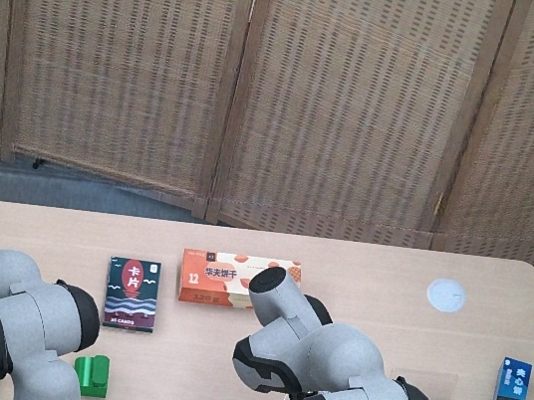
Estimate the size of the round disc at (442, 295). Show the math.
Physical size ≈ 7.8 cm
Edges: (426, 295), (466, 295)
Size in the image = 466 - 426 = 40 px
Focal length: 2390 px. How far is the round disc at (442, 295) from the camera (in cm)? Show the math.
Distance from the camera = focal length · physical size / size in the image = 2390 · 7.8 / 40 = 466.1 cm
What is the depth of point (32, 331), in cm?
370.2
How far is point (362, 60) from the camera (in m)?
4.819
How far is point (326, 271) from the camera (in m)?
4.597
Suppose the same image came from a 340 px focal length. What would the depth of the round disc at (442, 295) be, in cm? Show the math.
Distance from the camera = focal length · physical size / size in the image = 340 · 7.8 / 40 = 66.3 cm
